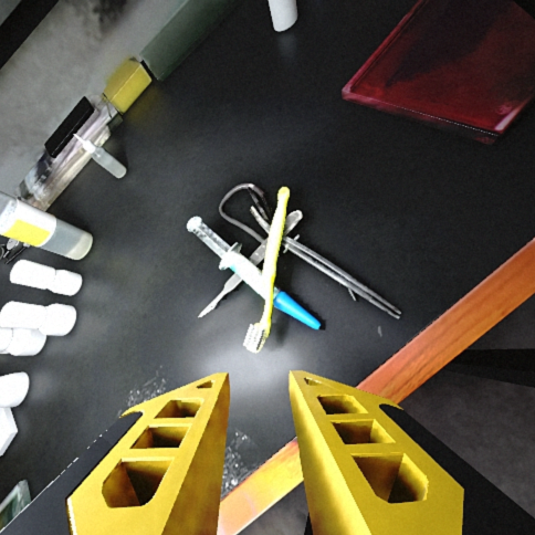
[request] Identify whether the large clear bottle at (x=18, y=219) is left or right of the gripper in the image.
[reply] left
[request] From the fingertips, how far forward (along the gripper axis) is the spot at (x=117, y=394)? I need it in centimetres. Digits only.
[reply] 10.3
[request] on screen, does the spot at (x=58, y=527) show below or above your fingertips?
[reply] below
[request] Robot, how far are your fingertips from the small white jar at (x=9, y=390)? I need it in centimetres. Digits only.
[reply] 36.5
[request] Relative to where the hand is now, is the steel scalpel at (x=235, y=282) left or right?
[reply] left
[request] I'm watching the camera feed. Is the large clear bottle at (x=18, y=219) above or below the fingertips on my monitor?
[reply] above
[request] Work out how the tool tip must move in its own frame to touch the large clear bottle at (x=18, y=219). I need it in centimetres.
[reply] left by 26.9; up by 4.6; forward by 19.3
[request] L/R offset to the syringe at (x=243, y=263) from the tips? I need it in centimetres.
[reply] left by 1.0
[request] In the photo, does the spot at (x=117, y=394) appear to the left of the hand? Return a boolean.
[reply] true
